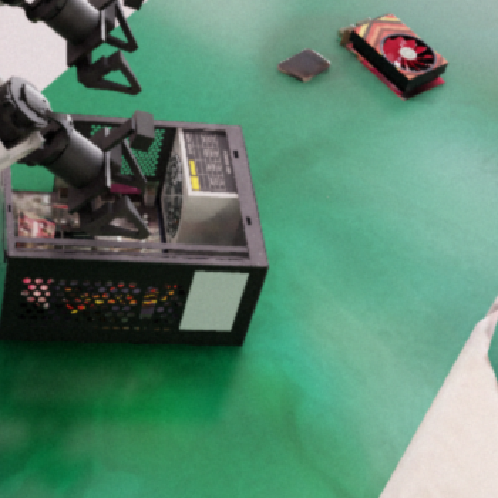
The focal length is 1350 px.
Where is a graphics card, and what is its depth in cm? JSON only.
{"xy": [384, 44], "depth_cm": 237.1}
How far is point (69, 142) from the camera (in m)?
1.574
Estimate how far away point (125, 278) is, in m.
1.756
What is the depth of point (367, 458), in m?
1.845
